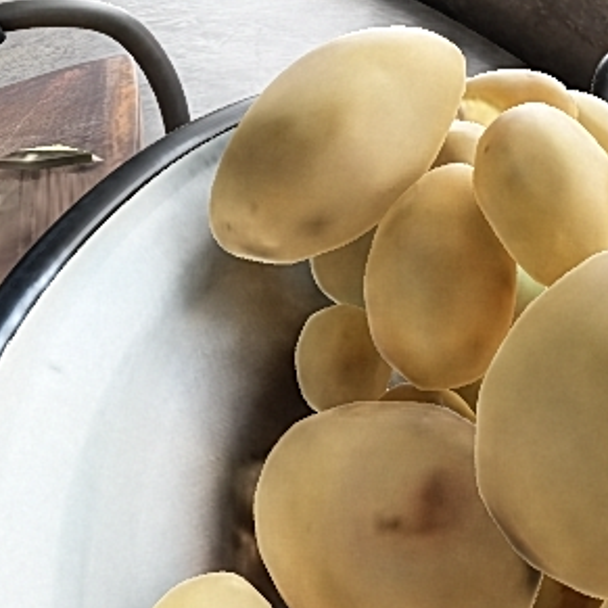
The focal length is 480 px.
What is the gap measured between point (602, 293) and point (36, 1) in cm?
24.2

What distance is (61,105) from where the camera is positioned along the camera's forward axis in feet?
1.06

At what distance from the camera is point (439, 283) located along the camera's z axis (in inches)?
5.01

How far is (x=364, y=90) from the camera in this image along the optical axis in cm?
13.7

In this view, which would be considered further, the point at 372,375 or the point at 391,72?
the point at 372,375

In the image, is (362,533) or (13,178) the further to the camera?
(13,178)

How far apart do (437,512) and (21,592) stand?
0.10 meters

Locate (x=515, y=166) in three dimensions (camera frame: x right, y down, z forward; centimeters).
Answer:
(5.3, -3.5, 11.1)

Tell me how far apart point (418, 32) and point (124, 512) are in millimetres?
185

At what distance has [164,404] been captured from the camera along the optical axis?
153 millimetres

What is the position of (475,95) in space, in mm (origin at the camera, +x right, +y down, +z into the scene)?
(77, -93, 193)

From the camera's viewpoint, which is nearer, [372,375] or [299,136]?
[299,136]

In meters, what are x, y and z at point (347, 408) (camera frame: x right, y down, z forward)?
(0.013, 0.030, 0.138)

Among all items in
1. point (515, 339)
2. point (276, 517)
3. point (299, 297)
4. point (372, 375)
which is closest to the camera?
point (515, 339)

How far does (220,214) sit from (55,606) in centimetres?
12.7

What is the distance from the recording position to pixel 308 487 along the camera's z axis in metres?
0.12

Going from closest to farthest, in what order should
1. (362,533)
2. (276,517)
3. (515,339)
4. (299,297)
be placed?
1. (515,339)
2. (362,533)
3. (276,517)
4. (299,297)

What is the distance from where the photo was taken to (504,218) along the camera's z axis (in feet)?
0.37

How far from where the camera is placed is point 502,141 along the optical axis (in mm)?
118

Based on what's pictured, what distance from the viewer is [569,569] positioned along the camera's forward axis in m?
0.06

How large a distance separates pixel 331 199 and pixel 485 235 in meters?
0.04

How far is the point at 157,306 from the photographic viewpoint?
162 millimetres

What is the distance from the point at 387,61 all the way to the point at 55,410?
146 millimetres
